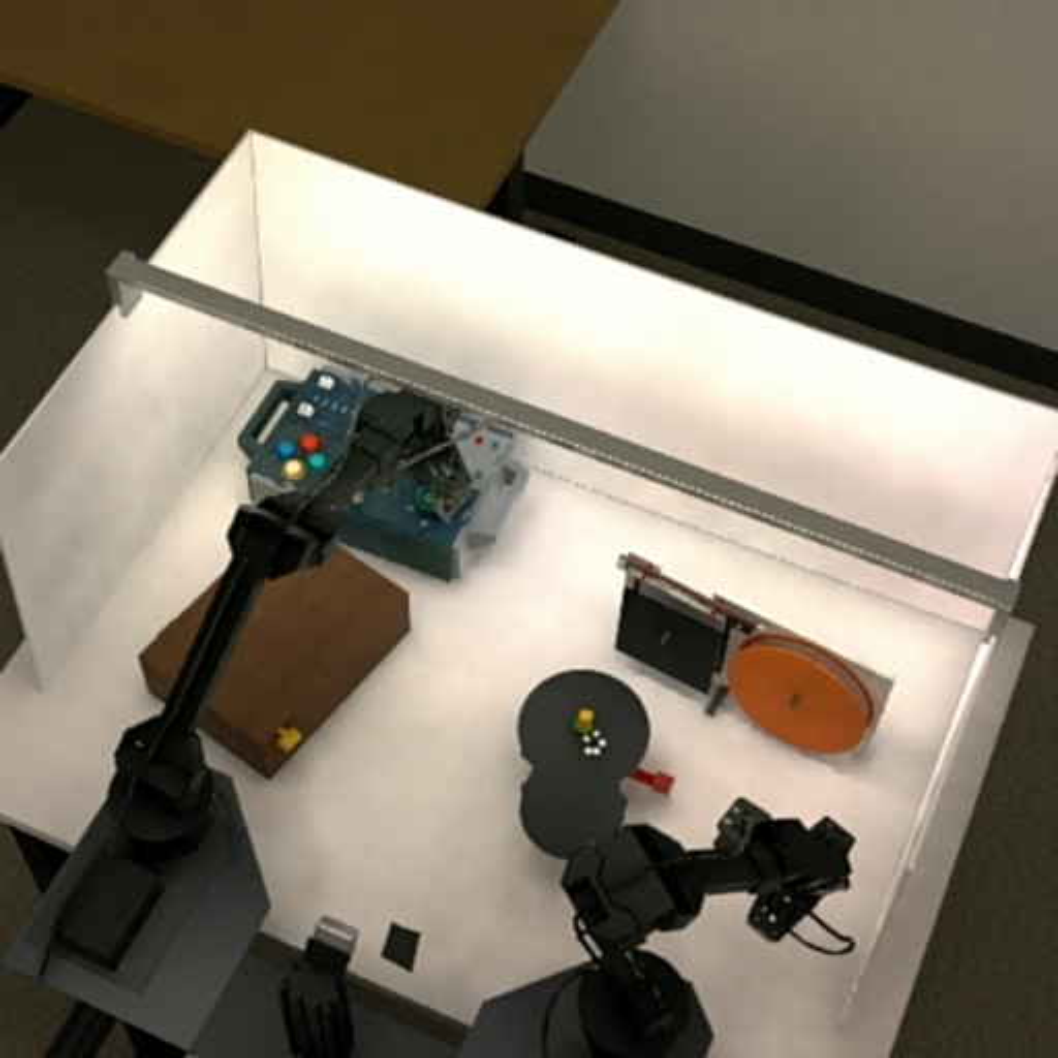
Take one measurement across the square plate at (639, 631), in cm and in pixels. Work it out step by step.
Actual span ≈ 14.0 cm
Opposite edges: (619, 616), (717, 665)
Span in the image = √((717 - 619)² + (665 - 616)²) = 110 px
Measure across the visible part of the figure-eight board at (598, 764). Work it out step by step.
Actual span ≈ 13.2 cm
Opposite edges: (531, 764), (638, 764)
Span in the image = 638 - 531 = 107 px
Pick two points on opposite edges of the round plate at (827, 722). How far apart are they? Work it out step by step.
Actual span ≈ 18.8 cm
Opposite edges: (731, 661), (861, 739)
Span in the image = √((861 - 731)² + (739 - 661)²) = 152 px
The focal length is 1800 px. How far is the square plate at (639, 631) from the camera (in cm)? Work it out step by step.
Distance from the camera = focal length · actual span / span in the image = 1800 · 14.0 / 110 = 229.1 cm
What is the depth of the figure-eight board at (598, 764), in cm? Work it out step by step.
Distance from the camera = focal length · actual span / span in the image = 1800 · 13.2 / 107 = 222.1 cm
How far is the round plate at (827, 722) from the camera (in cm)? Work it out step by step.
Distance from the camera = focal length · actual span / span in the image = 1800 · 18.8 / 152 = 222.6 cm
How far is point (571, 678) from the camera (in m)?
2.286
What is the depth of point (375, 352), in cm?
204.8
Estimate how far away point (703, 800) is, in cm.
230.7
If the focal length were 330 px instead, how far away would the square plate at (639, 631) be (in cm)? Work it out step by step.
Distance from the camera = focal length · actual span / span in the image = 330 · 14.0 / 110 = 42.0 cm
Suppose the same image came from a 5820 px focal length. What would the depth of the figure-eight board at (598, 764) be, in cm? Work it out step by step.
Distance from the camera = focal length · actual span / span in the image = 5820 · 13.2 / 107 = 718.0 cm
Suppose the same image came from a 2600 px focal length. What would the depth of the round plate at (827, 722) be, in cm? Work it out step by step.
Distance from the camera = focal length · actual span / span in the image = 2600 · 18.8 / 152 = 321.6 cm
